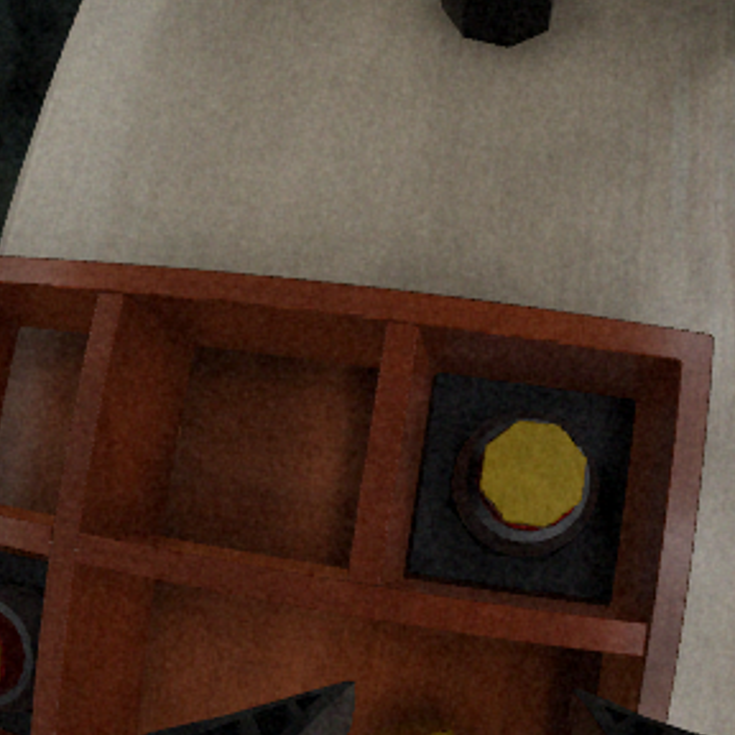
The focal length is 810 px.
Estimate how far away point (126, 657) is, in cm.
19.2
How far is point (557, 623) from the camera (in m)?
0.154
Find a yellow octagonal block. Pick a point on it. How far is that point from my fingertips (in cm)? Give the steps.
Where the fingertips would meet: at (462, 700), depth ≈ 11.6 cm
Yellow octagonal block: at (537, 481), depth ≈ 15.7 cm
Ahead = object depth - fingertip depth = 15.7 - 11.6 = 4.1 cm
Right of the fingertips ≈ 1.6 cm
Down from the fingertips ≈ -3.1 cm
Total distance = √(ahead² + right² + down²) = √(4.1² + 1.6² + (-3.1)²) = 5.4 cm
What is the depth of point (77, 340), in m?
0.217
